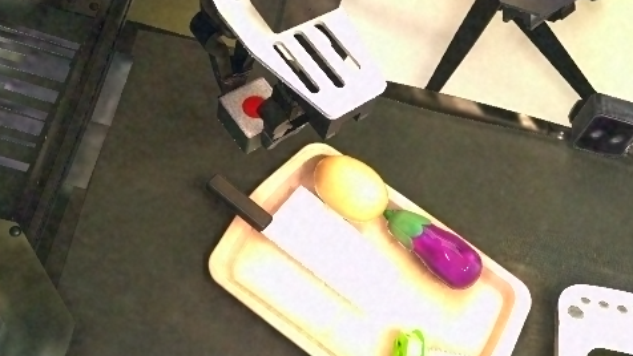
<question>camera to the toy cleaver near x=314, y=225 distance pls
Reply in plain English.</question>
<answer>Seen from the camera, the toy cleaver near x=314, y=225 lies at a depth of 630 millimeters.</answer>
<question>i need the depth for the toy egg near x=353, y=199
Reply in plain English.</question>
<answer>The camera sees the toy egg near x=353, y=199 at a depth of 615 millimeters.</answer>
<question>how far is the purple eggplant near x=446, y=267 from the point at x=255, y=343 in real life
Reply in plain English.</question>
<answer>distance from the point at x=255, y=343 to the purple eggplant near x=446, y=267 is roughly 152 millimeters</answer>
